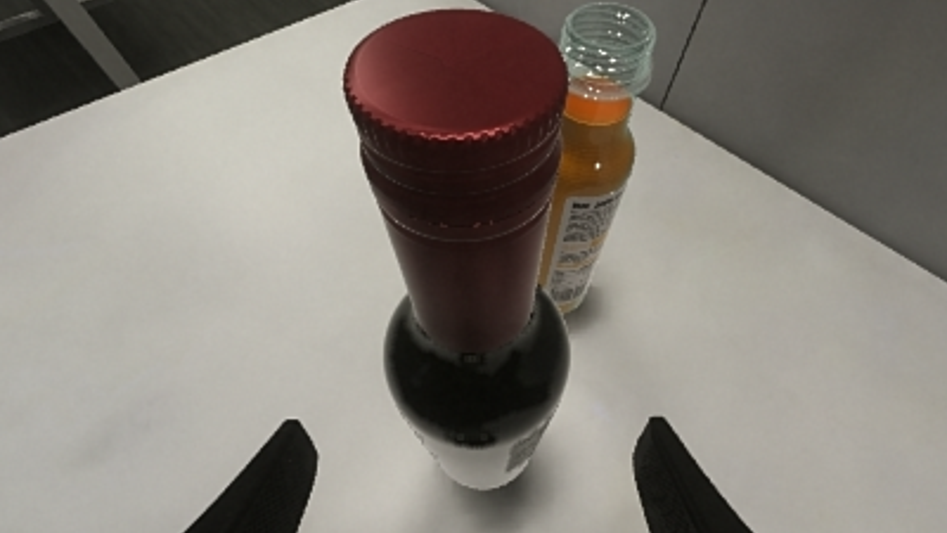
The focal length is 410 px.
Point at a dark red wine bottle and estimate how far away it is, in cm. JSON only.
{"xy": [469, 389], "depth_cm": 10.5}
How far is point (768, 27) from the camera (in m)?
0.315
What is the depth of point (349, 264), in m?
0.324
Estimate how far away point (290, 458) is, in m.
0.112
